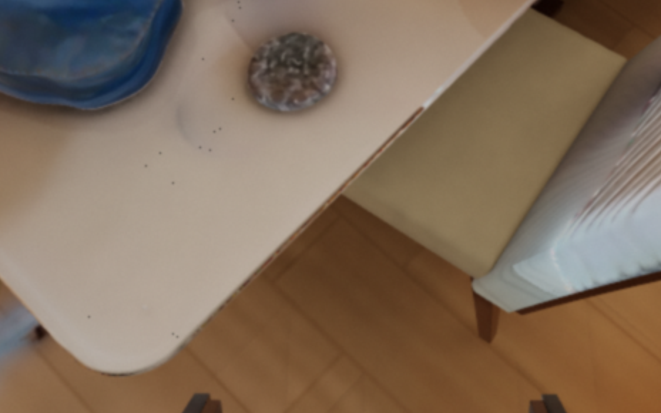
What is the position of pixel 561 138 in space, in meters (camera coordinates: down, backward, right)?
(-0.088, -0.805, 0.300)

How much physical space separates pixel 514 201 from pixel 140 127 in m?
0.474

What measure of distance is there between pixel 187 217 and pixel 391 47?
19.5cm

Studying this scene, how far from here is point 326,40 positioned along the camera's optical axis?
49.3cm

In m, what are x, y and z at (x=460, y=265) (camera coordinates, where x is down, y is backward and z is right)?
(0.076, -0.810, 0.169)

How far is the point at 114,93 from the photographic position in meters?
0.471

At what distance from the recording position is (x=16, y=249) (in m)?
0.450

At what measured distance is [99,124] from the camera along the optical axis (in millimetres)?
482

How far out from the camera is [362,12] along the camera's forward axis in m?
0.500

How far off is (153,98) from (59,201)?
98 millimetres

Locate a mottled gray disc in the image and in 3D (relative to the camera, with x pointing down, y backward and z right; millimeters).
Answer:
(278, 64), at (-103, -478, -37)

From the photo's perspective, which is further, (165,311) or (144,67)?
(144,67)

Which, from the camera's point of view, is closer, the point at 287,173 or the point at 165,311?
the point at 165,311

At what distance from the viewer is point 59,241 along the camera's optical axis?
0.449 m

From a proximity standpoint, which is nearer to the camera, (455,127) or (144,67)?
(144,67)

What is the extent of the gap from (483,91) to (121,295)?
569mm

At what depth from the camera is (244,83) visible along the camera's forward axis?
1.590 ft

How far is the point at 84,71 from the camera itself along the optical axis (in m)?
0.453
